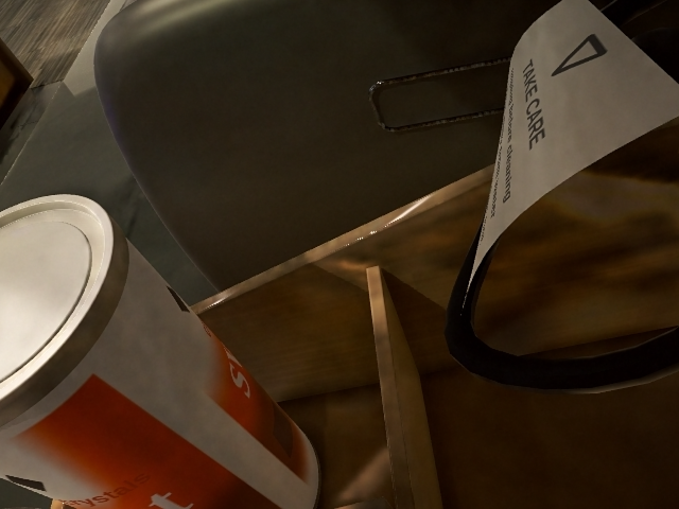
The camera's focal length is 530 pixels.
which is deeper the spot at pixel (505, 416) or the spot at pixel (149, 250)
=> The spot at pixel (149, 250) is the more distant one.
which is deeper the spot at pixel (612, 13) or the spot at pixel (605, 382)
=> The spot at pixel (612, 13) is the more distant one.
which is deeper the spot at pixel (160, 338) or the spot at pixel (220, 508)
=> The spot at pixel (220, 508) is the more distant one.
How much distance lies between the spot at pixel (505, 416) and the spot at pixel (629, 18), point to point? (in m)
=> Looks like 0.184 meters.
How far into the scene is the spot at pixel (629, 18), counting from the camera? (in m)
=> That's 0.144 meters.
I'd like to know the distance between the spot at pixel (149, 250) and the spot at pixel (220, 508). (in m)
=> Approximately 0.277 meters.
